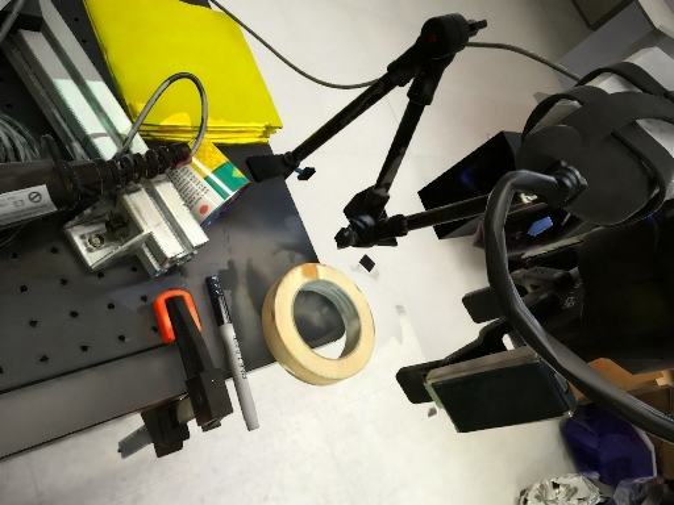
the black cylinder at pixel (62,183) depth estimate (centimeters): 33.1
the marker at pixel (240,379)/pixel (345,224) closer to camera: marker at pixel (240,379)
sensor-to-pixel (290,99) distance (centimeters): 175.0
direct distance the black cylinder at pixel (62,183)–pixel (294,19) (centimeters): 185.9
